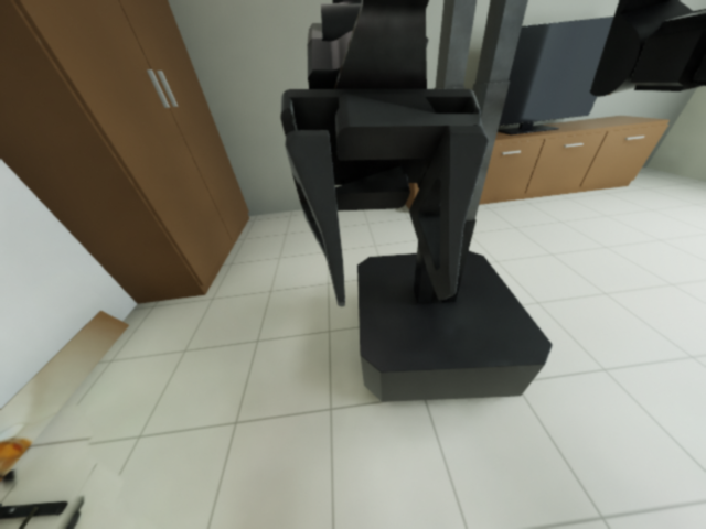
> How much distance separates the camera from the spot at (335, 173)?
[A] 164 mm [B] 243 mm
A
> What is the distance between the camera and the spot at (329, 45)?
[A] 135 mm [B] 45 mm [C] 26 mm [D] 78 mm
A
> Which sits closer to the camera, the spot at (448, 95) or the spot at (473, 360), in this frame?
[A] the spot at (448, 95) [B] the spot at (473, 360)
A
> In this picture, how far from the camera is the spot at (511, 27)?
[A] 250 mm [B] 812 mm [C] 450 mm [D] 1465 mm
C
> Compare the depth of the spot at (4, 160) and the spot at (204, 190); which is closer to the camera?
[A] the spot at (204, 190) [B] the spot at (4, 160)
B
